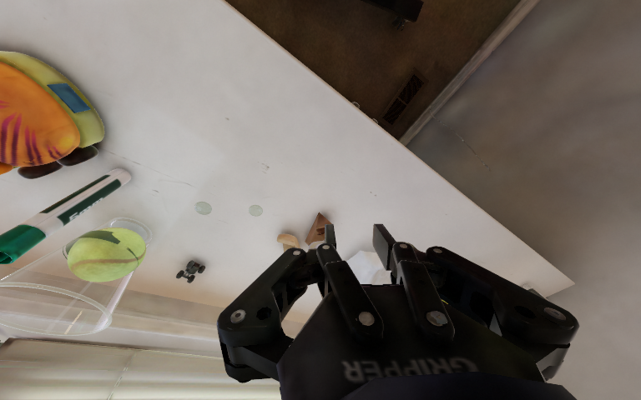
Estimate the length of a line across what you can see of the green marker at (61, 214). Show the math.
Real span ≈ 1.9 cm
Opposite edges: (54, 203), (68, 223)
Apparent span = √((68 − 54)² + (223 − 203)²) = 24 px
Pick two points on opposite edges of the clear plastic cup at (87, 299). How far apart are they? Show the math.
Real span ≈ 9.6 cm
Opposite edges: (59, 247), (104, 329)
Apparent span = √((104 − 59)² + (329 − 247)²) = 94 px
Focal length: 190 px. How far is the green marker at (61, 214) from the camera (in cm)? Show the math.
Distance = focal length × real span ÷ apparent span = 190 × 1.9 ÷ 24 = 15.0 cm
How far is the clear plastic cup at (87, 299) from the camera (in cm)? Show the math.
Distance = focal length × real span ÷ apparent span = 190 × 9.6 ÷ 94 = 19.4 cm
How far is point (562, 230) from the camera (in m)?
0.562
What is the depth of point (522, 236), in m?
0.629
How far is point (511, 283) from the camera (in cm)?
8.7
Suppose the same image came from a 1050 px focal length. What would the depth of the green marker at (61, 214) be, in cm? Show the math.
Distance = focal length × real span ÷ apparent span = 1050 × 1.9 ÷ 24 = 83.1 cm
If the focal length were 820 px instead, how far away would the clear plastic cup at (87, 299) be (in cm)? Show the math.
Distance = focal length × real span ÷ apparent span = 820 × 9.6 ÷ 94 = 83.7 cm
